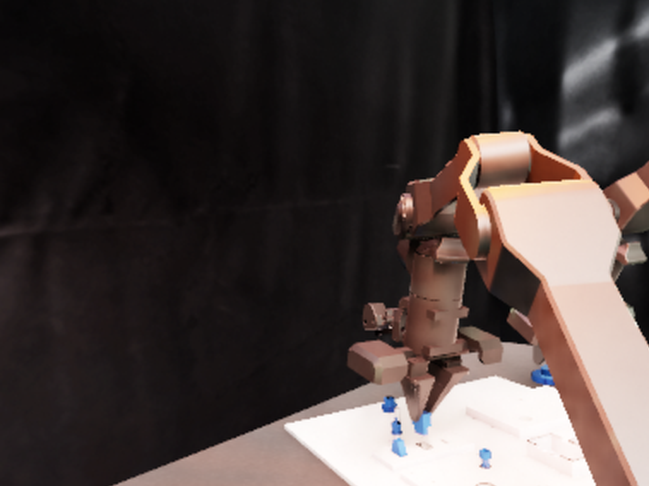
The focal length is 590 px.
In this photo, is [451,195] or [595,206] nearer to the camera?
[595,206]

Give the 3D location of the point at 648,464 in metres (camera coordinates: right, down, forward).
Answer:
(0.141, 0.098, 0.258)

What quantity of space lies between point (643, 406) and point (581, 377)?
0.029 meters

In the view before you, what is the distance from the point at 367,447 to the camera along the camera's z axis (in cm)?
72.8

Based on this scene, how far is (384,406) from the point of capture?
84.6 centimetres

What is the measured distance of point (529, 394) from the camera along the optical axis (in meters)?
0.850

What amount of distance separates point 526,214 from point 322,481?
431 millimetres

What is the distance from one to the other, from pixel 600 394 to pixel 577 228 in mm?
110

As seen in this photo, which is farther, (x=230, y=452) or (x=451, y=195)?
(x=230, y=452)

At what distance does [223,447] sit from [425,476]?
11.32 inches

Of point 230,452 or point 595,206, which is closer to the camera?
point 595,206

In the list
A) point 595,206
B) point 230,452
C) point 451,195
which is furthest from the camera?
point 230,452

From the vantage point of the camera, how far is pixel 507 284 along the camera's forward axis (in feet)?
1.194

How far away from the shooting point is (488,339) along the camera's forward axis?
0.691 meters

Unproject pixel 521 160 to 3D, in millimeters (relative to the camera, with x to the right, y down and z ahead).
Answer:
(140, -57, 441)

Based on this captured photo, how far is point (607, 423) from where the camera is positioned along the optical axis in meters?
0.273

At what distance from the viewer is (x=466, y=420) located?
80.1 cm

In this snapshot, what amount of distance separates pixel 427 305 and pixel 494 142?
0.239m

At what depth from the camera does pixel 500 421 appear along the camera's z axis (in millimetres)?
756

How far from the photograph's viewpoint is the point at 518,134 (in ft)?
1.475

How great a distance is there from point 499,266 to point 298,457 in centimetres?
46.4

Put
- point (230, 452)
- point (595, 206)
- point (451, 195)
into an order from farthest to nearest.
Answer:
1. point (230, 452)
2. point (451, 195)
3. point (595, 206)

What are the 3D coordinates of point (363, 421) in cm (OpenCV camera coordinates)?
(5.5, 25.5, 81.5)
